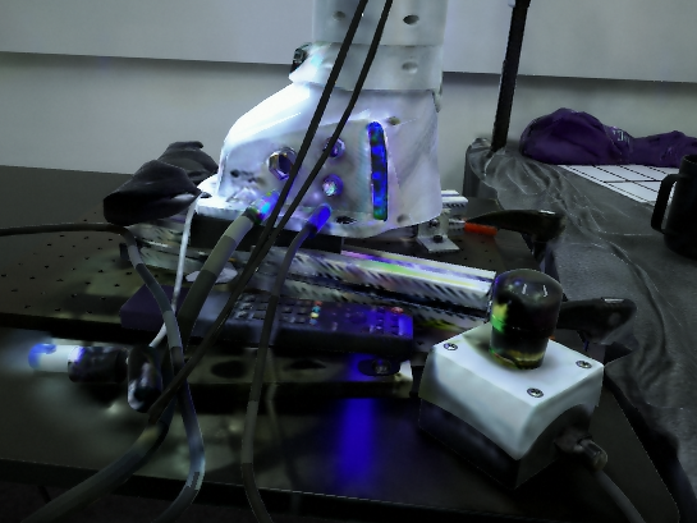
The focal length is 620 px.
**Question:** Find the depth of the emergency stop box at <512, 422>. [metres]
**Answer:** about 0.327 m

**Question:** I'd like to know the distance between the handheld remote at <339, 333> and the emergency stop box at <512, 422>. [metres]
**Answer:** about 0.143 m

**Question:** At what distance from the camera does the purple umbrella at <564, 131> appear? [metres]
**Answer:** about 1.074 m

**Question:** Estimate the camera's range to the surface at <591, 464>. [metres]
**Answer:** about 0.332 m

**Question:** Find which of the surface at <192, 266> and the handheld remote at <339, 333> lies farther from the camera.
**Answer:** the surface at <192, 266>

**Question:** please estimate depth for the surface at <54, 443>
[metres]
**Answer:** about 0.347 m

